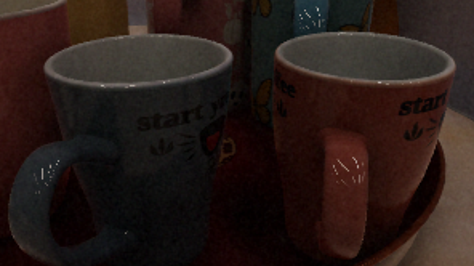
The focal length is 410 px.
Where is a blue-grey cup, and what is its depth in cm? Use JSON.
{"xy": [168, 159], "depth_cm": 14.1}
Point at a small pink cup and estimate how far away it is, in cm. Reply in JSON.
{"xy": [381, 98], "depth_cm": 13.4}
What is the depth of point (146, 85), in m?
0.127
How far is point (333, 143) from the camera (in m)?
0.126
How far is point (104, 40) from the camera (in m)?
0.180
